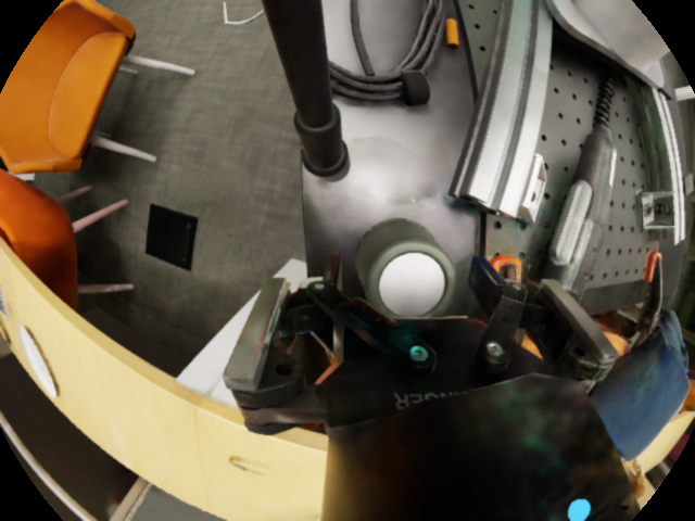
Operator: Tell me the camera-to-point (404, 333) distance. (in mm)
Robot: Point (404, 333) lies at roughly 83 mm from the camera.
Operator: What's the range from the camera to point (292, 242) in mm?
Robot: In this image, the depth of point (292, 242) is roughly 983 mm.
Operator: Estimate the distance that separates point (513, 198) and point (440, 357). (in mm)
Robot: The Euclidean distance from point (513, 198) to point (440, 357) measures 120 mm.
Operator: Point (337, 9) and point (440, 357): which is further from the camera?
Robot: Between point (337, 9) and point (440, 357), the more distant from the lens is point (337, 9).
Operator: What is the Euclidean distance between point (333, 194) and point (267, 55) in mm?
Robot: The estimated distance from point (267, 55) to point (333, 194) is 1046 mm.
